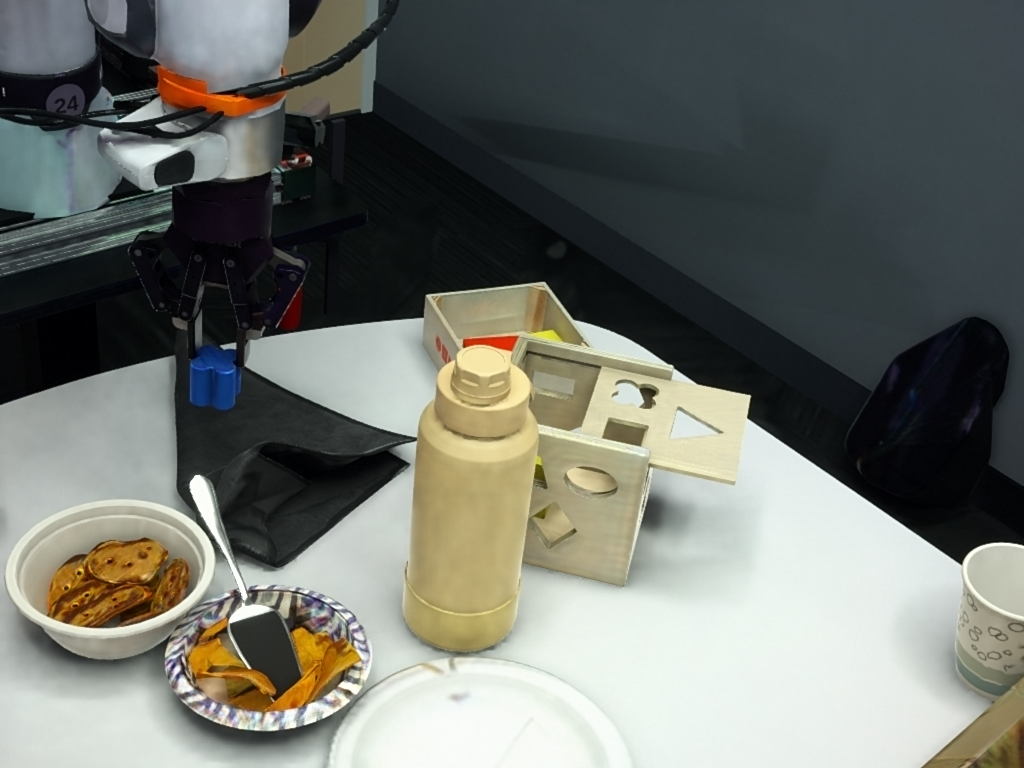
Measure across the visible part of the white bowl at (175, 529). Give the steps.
Real size ≈ 14.0 cm
Opposite edges: (52, 637), (163, 506)
Size in pixels = √((163 - 52)² + (637 - 506)²) = 172 px
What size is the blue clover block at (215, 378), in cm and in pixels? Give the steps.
Real size ≈ 4.9 cm
Opposite edges: (215, 347), (215, 407)
Size in pixels = 407 - 347 = 60 px
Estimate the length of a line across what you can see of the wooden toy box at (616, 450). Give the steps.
Real size ≈ 19.5 cm
Opposite edges: (589, 578), (636, 358)
Size in pixels = √((636 - 589)² + (578 - 358)²) = 225 px
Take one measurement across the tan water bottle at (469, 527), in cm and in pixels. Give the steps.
Real size ≈ 8.8 cm
Opposite edges: (411, 521), (525, 533)
Size in pixels = √((525 - 411)² + (533 - 521)²) = 115 px
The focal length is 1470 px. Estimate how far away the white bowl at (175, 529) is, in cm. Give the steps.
Distance from the camera = focal length · real size / size in pixels = 1470 · 14.0 / 172 = 119.7 cm
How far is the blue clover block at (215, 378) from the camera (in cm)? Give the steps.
Distance from the camera = focal length · real size / size in pixels = 1470 · 4.9 / 60 = 120.1 cm
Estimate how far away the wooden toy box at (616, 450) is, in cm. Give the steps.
Distance from the camera = focal length · real size / size in pixels = 1470 · 19.5 / 225 = 127.4 cm
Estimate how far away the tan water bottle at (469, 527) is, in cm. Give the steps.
Distance from the camera = focal length · real size / size in pixels = 1470 · 8.8 / 115 = 112.5 cm
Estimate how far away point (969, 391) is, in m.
2.462
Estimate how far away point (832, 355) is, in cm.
277.7
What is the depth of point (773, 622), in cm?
123.3
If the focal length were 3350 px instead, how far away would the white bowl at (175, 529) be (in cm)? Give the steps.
Distance from the camera = focal length · real size / size in pixels = 3350 · 14.0 / 172 = 272.7 cm
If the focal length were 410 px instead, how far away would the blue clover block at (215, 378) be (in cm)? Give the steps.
Distance from the camera = focal length · real size / size in pixels = 410 · 4.9 / 60 = 33.5 cm
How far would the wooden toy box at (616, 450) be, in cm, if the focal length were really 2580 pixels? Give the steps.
Distance from the camera = focal length · real size / size in pixels = 2580 · 19.5 / 225 = 223.6 cm
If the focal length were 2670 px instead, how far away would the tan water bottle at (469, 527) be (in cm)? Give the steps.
Distance from the camera = focal length · real size / size in pixels = 2670 · 8.8 / 115 = 204.3 cm
